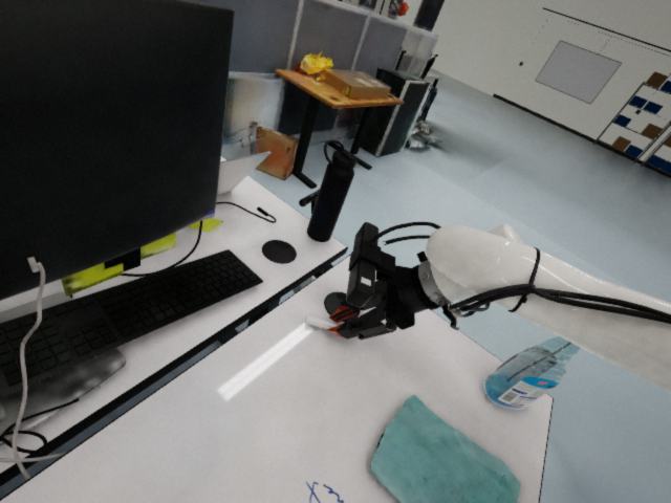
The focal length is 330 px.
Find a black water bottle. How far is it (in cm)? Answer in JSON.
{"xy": [332, 194], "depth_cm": 84.7}
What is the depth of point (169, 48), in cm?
40.6
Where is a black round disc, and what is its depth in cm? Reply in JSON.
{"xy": [285, 253], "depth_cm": 86.4}
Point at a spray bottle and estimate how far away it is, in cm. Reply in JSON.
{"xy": [503, 390], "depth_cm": 68.2}
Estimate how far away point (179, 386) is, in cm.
55.0
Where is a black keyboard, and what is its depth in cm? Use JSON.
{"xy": [98, 327], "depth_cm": 54.7}
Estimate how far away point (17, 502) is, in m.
0.396
